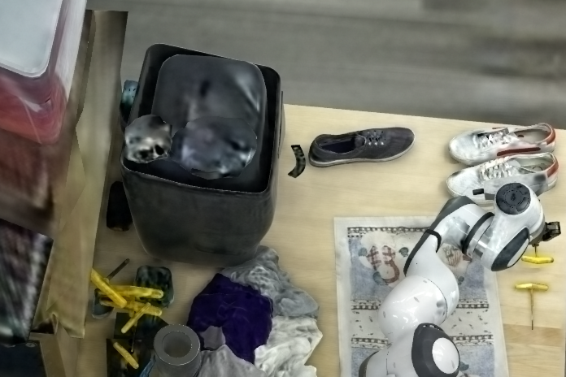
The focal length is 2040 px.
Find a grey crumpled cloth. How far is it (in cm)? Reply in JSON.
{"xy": [297, 304], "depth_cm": 424.5}
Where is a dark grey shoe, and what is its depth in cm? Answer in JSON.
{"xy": [327, 154], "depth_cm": 443.3}
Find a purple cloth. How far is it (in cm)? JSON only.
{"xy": [244, 332], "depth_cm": 415.4}
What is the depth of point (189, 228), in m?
4.197
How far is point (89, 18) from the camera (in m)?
4.265
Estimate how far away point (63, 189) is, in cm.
405.3
